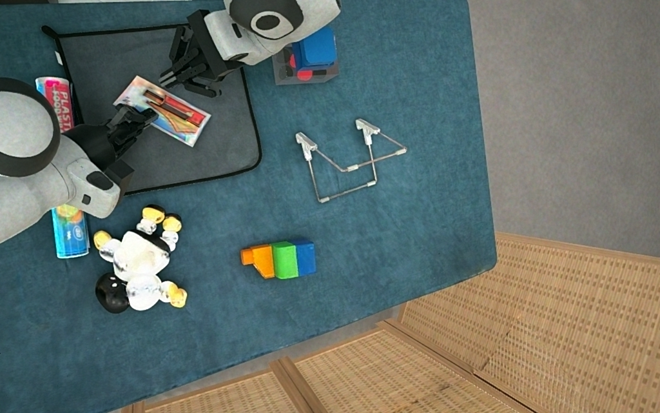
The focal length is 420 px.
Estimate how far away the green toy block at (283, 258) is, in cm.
89.8
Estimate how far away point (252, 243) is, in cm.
85.7
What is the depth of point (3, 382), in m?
0.711
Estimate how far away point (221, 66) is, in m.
0.622
